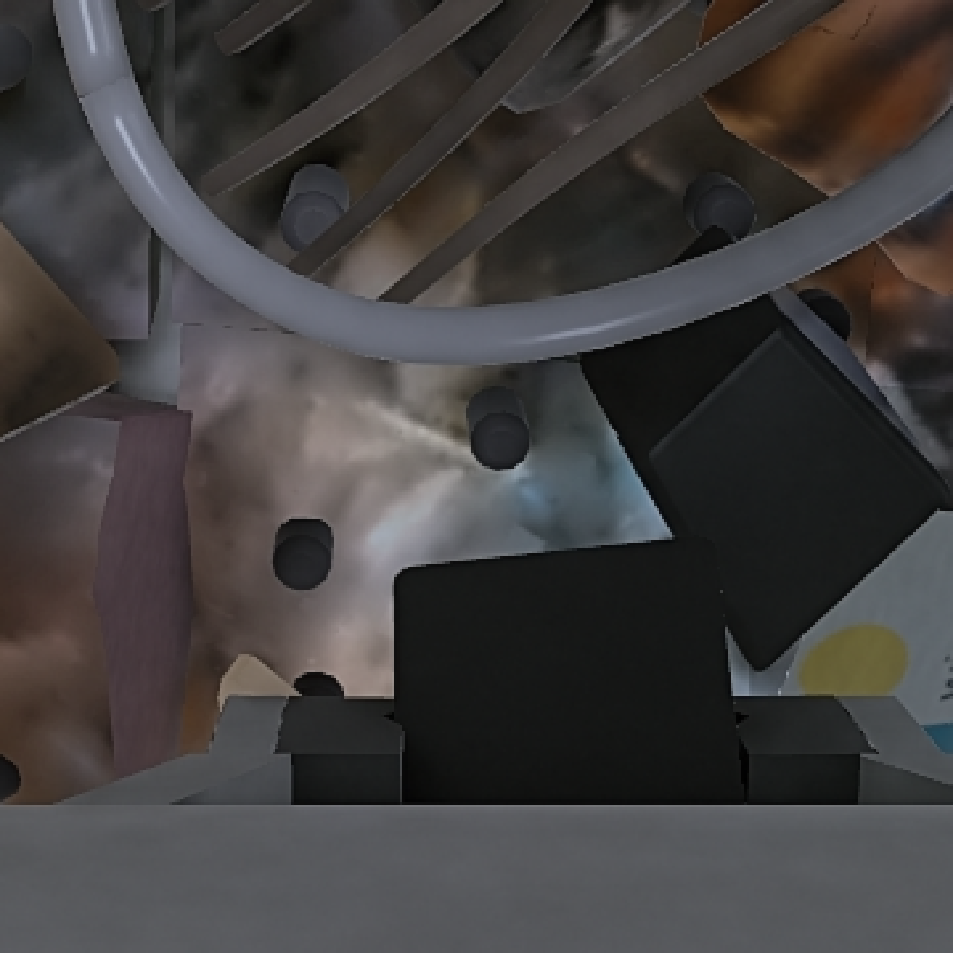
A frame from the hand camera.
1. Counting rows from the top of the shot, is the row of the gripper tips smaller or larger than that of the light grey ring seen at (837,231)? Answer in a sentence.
The row number is larger for the gripper tips.
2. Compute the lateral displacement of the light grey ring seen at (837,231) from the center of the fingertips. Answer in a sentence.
Measured left/right from the fingertips, the light grey ring seen at (837,231) sits 2.6 cm right.
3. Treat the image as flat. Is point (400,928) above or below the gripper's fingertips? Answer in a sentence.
In the image, point (400,928) is below the gripper's fingertips.
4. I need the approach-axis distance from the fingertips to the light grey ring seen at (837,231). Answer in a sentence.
The light grey ring seen at (837,231) lies ahead of the gripper tips, along the gripper axis, by 1.6 cm.
